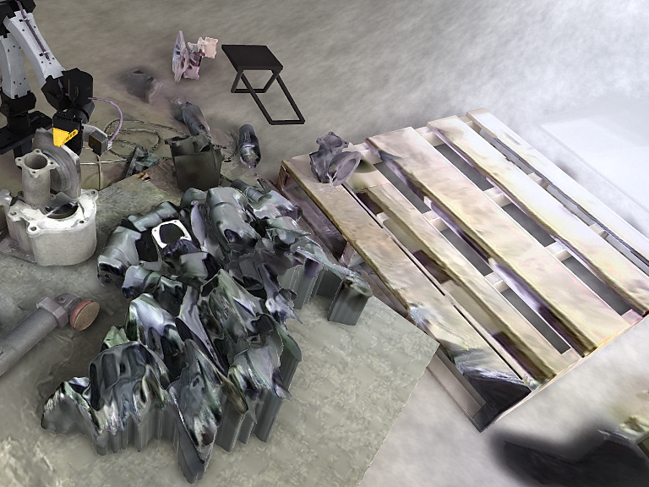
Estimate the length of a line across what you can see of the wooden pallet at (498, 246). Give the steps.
Real size: about 103.3 cm
Edges: (401, 129), (590, 357)
Size in pixels = sqrt((590 - 401)^2 + (357 - 129)^2) = 296 px
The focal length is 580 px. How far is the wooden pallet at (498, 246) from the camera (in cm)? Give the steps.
Depth = focal length * real size / size in pixels = 580 * 103.3 / 296 = 202.4 cm
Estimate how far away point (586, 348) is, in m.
1.63
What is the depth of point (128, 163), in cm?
192.5
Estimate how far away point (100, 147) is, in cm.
139.7
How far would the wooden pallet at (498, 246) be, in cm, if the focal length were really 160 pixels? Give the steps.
Depth = focal length * real size / size in pixels = 160 * 103.3 / 296 = 55.8 cm
